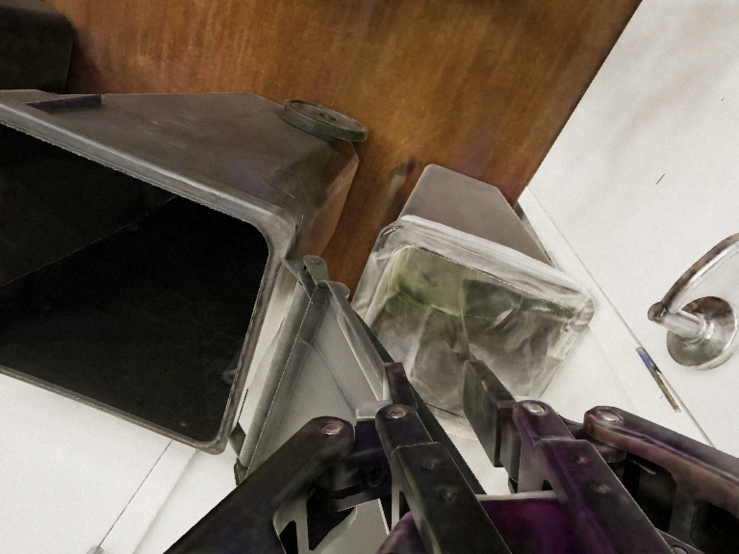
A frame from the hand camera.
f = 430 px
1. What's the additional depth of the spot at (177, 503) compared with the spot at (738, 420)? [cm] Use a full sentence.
How much farther the spot at (177, 503) is than the spot at (738, 420) from the camera: 38.8 cm.
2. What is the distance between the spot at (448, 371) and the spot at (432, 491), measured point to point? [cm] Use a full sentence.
Measured point to point, the spot at (448, 371) and the spot at (432, 491) are 88.8 cm apart.
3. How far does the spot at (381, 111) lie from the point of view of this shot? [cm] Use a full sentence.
Seen from the camera, the spot at (381, 111) lies at a depth of 126.9 cm.
